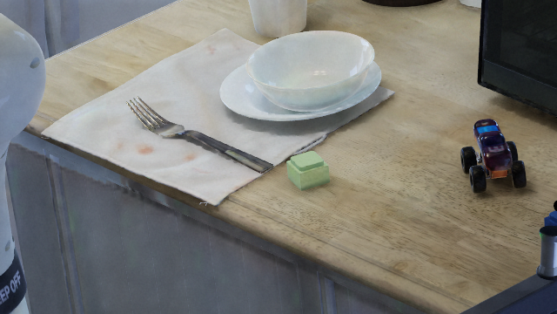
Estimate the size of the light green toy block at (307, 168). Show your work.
Real size: about 3.6 cm
Opposite edges: (302, 153), (313, 187)
Size in the image = sqrt((313 - 302)^2 + (187 - 153)^2) = 36 px
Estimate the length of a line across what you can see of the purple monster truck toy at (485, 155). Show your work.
Real size: about 5.7 cm
Opposite edges: (460, 159), (517, 151)
Size in the image = sqrt((517 - 460)^2 + (159 - 151)^2) = 58 px
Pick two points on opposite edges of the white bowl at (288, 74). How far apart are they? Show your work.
Real size: about 13.0 cm
Opposite edges: (254, 82), (374, 58)
Size in the image = sqrt((374 - 254)^2 + (82 - 58)^2) = 122 px
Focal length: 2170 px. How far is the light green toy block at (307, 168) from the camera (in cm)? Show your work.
Depth = focal length * real size / size in the image = 2170 * 3.6 / 36 = 217.0 cm
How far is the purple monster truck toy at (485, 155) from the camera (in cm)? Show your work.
Depth = focal length * real size / size in the image = 2170 * 5.7 / 58 = 213.3 cm
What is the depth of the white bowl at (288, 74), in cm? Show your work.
Depth = focal length * real size / size in the image = 2170 * 13.0 / 122 = 231.2 cm
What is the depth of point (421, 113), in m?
2.261
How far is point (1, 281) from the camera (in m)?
1.780
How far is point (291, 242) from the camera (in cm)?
206.5
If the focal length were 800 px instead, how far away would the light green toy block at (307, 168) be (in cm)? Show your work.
Depth = focal length * real size / size in the image = 800 * 3.6 / 36 = 80.0 cm
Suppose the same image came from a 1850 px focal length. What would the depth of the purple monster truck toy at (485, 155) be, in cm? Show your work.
Depth = focal length * real size / size in the image = 1850 * 5.7 / 58 = 181.8 cm
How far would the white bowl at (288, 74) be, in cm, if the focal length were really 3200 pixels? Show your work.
Depth = focal length * real size / size in the image = 3200 * 13.0 / 122 = 341.0 cm
